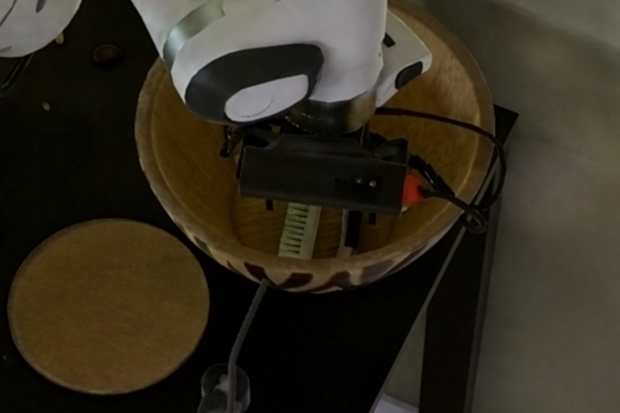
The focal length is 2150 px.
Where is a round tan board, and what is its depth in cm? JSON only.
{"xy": [139, 295], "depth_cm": 194.5}
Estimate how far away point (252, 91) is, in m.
1.64
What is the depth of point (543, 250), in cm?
221.6
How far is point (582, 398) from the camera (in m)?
2.42
